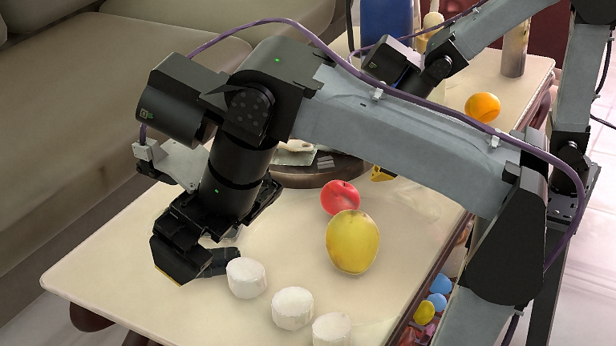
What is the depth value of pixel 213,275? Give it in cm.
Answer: It's about 113.8 centimetres away.
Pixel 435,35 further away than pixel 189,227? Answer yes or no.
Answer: yes
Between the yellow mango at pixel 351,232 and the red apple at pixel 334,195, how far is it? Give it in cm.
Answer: It's about 13.2 centimetres.
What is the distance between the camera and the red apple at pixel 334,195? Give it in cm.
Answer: 120.1 centimetres from the camera.
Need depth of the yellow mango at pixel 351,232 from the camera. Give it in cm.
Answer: That's 108.5 centimetres.
